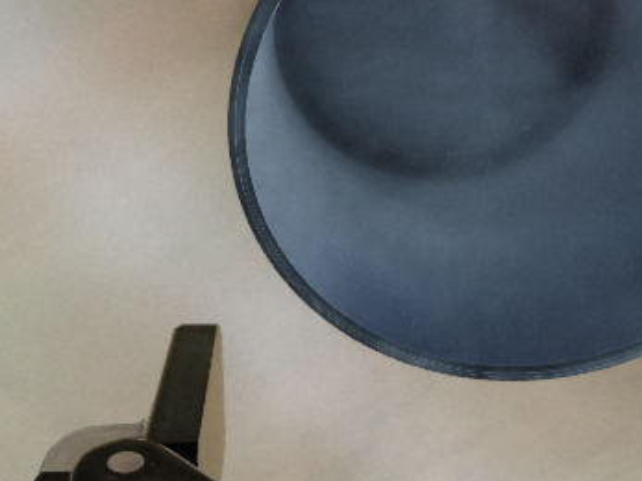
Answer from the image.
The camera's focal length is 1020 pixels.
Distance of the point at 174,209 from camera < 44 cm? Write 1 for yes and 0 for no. 1
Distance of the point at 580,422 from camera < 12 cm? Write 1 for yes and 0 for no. 0
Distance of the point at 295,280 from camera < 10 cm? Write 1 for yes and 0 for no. 0
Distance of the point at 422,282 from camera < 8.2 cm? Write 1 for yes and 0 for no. 0
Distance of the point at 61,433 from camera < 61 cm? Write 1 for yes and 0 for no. 1
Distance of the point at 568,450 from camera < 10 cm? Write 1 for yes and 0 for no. 0
